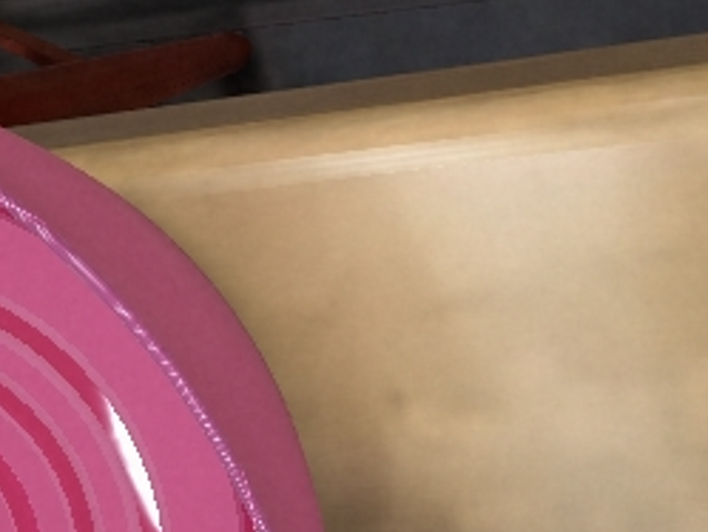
Q: Depth of the spot at pixel (587,413) from the viewer?
A: Approximately 15.9 cm
Q: Depth of the spot at pixel (413,223) from the viewer?
A: Approximately 15.8 cm
Q: Depth of the spot at pixel (669,391) from the viewer?
A: Approximately 15.6 cm
Q: Depth of the spot at pixel (297,254) from the viewer?
A: Approximately 16.1 cm
